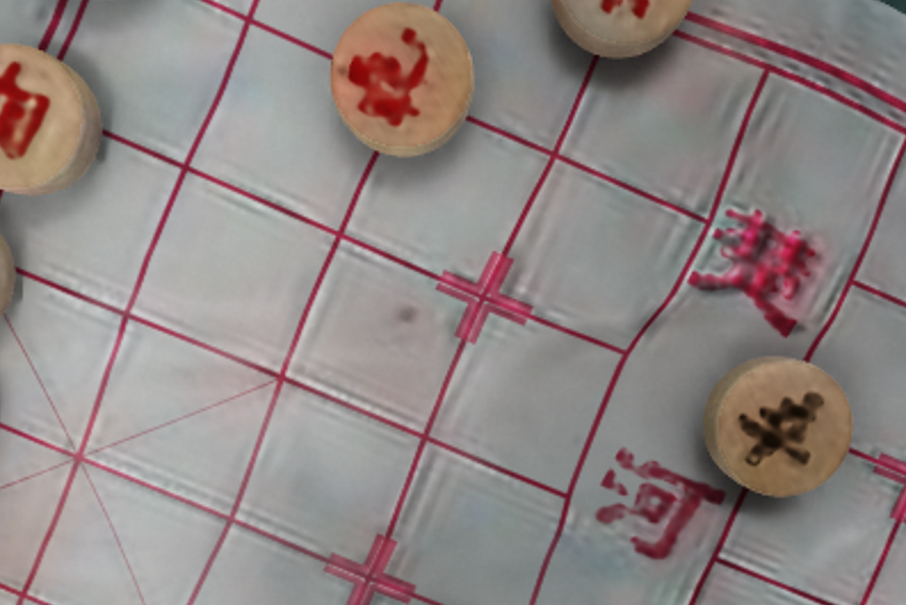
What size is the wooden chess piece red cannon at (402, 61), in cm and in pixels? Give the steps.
Real size ≈ 2.5 cm
Edges: (402, 2), (402, 156)
Size in the image = 156 - 2 = 154 px
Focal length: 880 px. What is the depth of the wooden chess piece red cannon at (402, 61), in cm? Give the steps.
Depth = focal length × real size / size in the image = 880 × 2.5 / 154 = 14.3 cm
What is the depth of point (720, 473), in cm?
16.7
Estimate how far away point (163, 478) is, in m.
0.166
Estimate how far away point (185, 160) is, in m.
0.160
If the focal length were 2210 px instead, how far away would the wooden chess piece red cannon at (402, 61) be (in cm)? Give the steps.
Depth = focal length × real size / size in the image = 2210 × 2.5 / 154 = 35.9 cm
